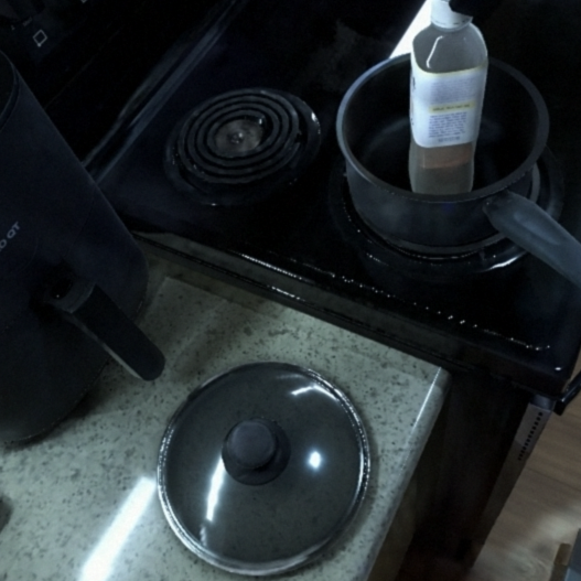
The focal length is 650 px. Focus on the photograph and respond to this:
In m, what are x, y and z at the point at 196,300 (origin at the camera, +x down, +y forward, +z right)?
(0.011, 0.709, -0.103)

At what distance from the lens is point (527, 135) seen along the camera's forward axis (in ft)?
2.077

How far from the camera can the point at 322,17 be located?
851mm

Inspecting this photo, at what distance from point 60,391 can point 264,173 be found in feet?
1.006

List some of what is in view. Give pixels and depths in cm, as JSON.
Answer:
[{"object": "grey saucepan", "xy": [507, 114], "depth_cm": 65.6}, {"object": "black appliance", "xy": [47, 366], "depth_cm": 59.0}, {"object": "bottle", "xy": [454, 81], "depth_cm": 51.2}]

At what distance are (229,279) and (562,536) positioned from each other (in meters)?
0.999

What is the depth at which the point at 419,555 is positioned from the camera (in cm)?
134.2

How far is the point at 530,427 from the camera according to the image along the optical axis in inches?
25.09

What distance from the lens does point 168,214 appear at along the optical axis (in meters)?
0.695

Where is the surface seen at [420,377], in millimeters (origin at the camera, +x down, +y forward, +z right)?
(83, 624, 123)

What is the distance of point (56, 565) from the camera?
0.584m

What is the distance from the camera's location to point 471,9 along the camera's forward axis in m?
0.461

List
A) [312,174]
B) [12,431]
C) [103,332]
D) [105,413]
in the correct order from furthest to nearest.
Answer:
[312,174]
[105,413]
[12,431]
[103,332]

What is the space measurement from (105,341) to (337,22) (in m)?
0.532

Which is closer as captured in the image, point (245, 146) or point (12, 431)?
point (12, 431)

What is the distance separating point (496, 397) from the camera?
0.617 metres

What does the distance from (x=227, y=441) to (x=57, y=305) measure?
18.9cm

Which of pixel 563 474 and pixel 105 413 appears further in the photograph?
pixel 563 474
